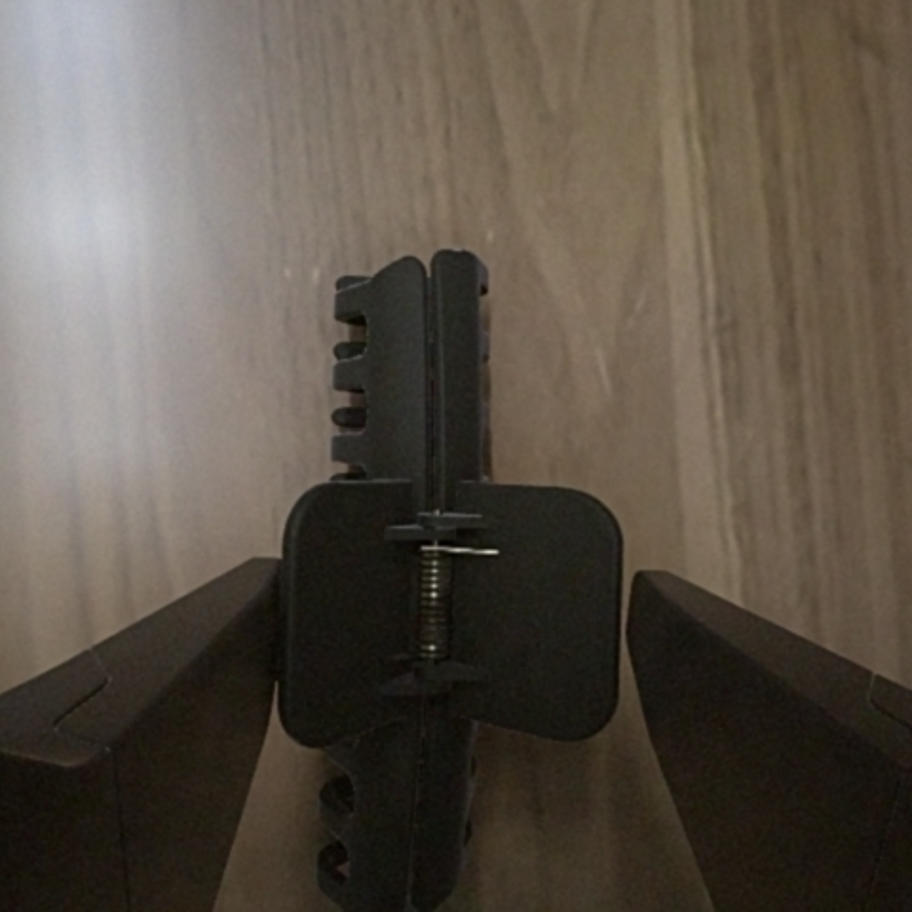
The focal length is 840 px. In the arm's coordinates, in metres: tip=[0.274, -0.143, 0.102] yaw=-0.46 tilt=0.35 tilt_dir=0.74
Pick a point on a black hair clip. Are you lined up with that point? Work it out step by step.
Black hair clip: pixel (394, 610)
Where the gripper would land: (446, 594)
Offset right in the image ≈ -0.008 m
Offset up in the image ≈ -0.003 m
Image right, in the arm's axes = (cos(yaw), sin(yaw)) = (cos(-0.46), sin(-0.46)) = (0.896, -0.444)
Image up, in the arm's axes = (-sin(yaw), cos(yaw)) = (0.444, 0.896)
Move = offset right · image right + offset up · image up = -0.008 · (0.896, -0.444) + (-0.003) · (0.444, 0.896) = (-0.009, 0.001) m
Target = tip + move = (0.274, -0.143) + (-0.009, 0.001) = (0.265, -0.142) m
Distance to move = √((-0.009)² + 0.001²) = 0.009 m
Lined up (within 0.02 m)? 0.009 < 0.02, so yes
